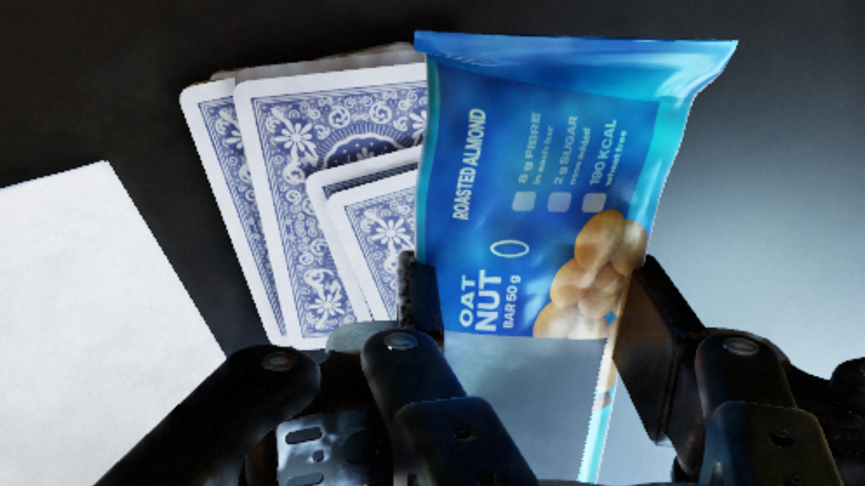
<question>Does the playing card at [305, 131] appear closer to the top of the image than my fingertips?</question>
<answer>yes</answer>
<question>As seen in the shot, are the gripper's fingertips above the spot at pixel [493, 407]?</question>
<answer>yes</answer>
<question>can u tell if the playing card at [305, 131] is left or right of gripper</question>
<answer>left</answer>
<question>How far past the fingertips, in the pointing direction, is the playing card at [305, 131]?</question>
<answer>60 mm</answer>
